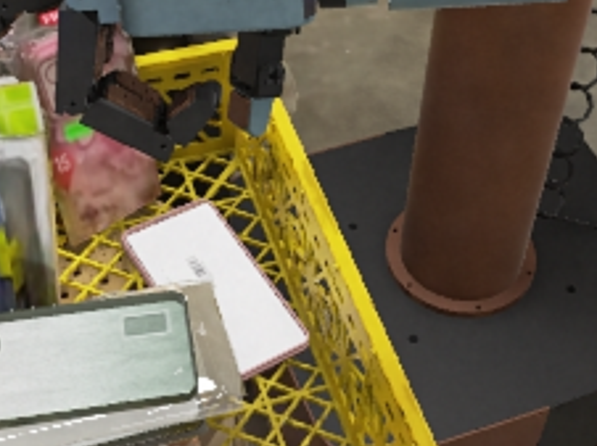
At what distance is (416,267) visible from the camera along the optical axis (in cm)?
147.4

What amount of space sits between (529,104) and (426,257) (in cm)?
28.7

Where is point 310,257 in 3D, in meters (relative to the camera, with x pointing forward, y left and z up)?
(0.892, -0.009, -0.025)

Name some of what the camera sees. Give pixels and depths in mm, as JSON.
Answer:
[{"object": "phone case", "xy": [67, 344], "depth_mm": 776}]

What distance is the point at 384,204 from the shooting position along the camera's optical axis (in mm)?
1586

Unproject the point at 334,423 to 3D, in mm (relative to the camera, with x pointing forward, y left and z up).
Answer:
(1370, -41, -225)

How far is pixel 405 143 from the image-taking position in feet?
5.446

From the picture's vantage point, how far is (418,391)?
140.0 centimetres

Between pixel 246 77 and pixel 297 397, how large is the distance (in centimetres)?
29.9

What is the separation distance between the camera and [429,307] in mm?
1473

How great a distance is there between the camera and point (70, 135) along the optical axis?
0.930m

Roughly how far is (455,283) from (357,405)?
0.626 m

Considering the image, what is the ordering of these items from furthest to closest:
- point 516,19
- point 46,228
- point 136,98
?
point 516,19 → point 46,228 → point 136,98

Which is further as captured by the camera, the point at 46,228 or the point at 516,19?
the point at 516,19

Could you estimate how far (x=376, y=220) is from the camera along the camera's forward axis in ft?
5.143

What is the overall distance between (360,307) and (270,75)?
0.198 m

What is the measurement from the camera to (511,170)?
129.5 cm
